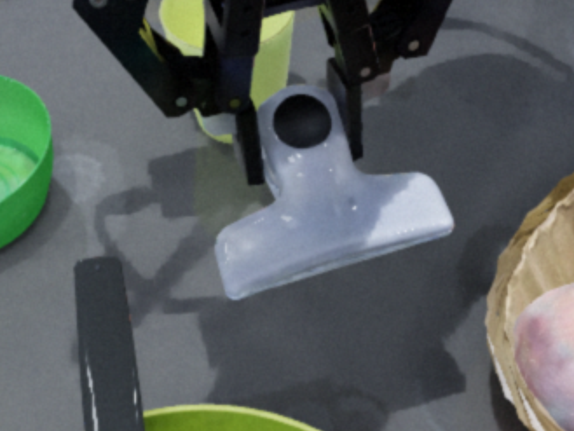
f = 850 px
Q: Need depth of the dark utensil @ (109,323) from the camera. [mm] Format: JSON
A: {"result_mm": 316}
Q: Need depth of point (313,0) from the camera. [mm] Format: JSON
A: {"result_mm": 277}
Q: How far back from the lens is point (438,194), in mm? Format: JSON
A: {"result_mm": 317}
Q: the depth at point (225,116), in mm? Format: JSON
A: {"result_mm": 302}
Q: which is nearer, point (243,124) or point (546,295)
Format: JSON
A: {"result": "point (243,124)"}
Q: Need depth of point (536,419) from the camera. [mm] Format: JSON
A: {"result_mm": 342}
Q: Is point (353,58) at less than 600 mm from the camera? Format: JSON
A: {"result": true}
